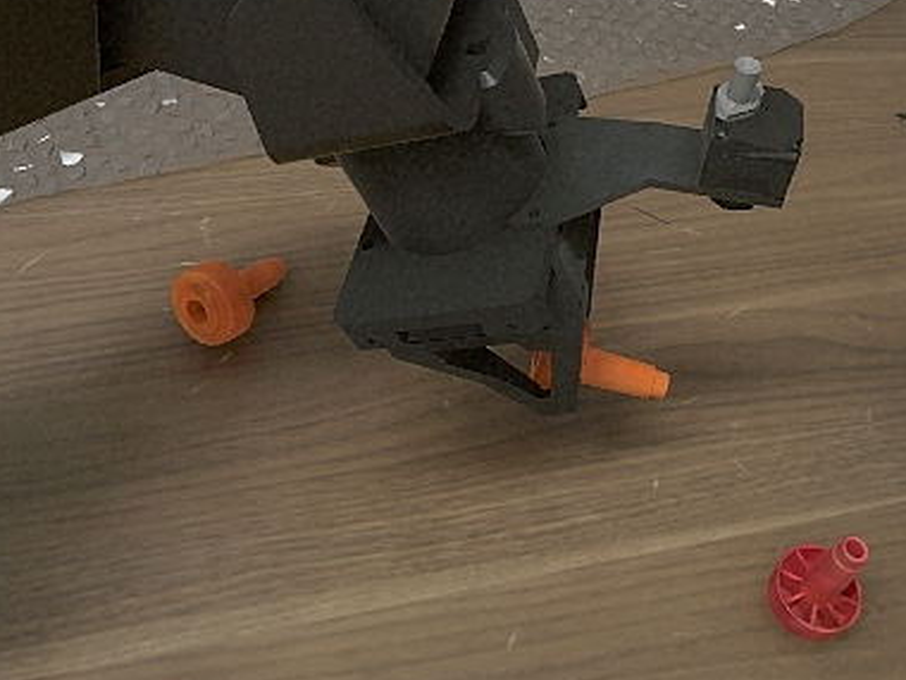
Q1. To grasp the red toy near (816, 592), what opening width is needed? (Unit: cm) Round it. Reply in plain English.
A1. Looks like 4 cm.

Q2. the depth at the red toy near (816, 592)? (Unit: cm) Round it. Reply in plain English.
A2. 38 cm or so.

